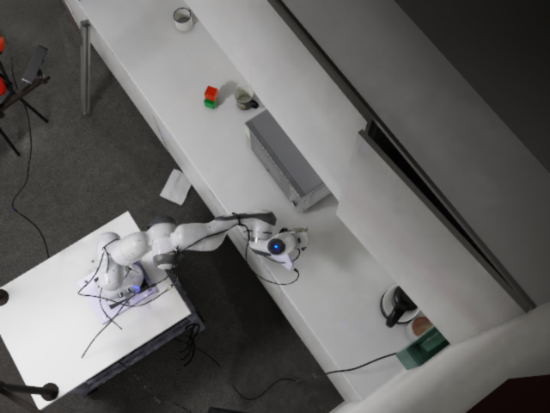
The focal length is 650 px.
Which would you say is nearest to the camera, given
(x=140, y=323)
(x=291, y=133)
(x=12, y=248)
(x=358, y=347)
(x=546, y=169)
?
(x=546, y=169)

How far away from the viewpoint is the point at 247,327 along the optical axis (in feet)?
12.351

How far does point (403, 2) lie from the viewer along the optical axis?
128.5 cm

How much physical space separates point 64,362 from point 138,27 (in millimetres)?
1709

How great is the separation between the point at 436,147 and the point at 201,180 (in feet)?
6.235

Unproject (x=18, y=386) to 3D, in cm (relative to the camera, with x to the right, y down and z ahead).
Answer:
(-101.3, 71.1, 255.3)

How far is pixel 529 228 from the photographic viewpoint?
134.9 cm

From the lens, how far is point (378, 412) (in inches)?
71.69

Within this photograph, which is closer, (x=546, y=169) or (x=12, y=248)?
(x=546, y=169)

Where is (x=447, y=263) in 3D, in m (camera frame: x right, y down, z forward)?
(0.468, 0.155, 1.755)

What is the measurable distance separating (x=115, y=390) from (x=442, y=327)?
2.184m

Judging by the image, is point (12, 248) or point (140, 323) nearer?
point (140, 323)

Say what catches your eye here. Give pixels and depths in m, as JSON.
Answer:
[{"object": "black mug", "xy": [242, 98], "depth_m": 3.210}, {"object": "grey metallic bar", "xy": [86, 69], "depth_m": 3.793}, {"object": "enamel mug", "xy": [184, 23], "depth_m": 3.280}, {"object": "white rectangular sheet", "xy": [177, 178], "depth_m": 4.041}, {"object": "white panel", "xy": [438, 249], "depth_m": 1.738}]

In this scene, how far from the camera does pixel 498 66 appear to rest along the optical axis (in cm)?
123.8

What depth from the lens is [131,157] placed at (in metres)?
4.099

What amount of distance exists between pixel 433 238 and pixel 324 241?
129.0cm

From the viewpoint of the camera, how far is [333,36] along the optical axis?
5.385 feet

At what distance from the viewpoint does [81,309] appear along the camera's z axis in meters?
3.061
